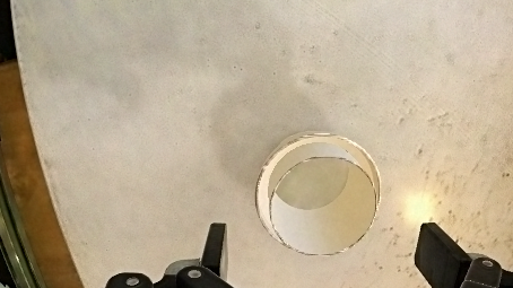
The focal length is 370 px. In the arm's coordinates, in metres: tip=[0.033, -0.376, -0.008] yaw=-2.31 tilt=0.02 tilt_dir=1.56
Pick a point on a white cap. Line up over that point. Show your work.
White cap: at (315, 168)
Going straight down, the gripper lands at: (302, 174)
Error right in the picture ≈ 0.009 m
Error up in the picture ≈ 0.004 m
Picture right, in the arm's axes = (cos(yaw), sin(yaw)) = (cos(-2.31), sin(-2.31)) = (-0.674, -0.739)
Picture up, in the arm's axes = (-sin(yaw), cos(yaw)) = (0.739, -0.674)
Move = error right · picture right + error up · picture up = 0.009 · (-0.674, -0.739) + 0.004 · (0.739, -0.674) = (-0.003, -0.009) m
New position = tip + move = (0.033, -0.376) + (-0.003, -0.009) = (0.030, -0.385) m
Length of the move = √((-0.003)² + (-0.009)²) = 0.009 m
Lined up before the move (within 0.02 m)? 0.009 < 0.02, so yes
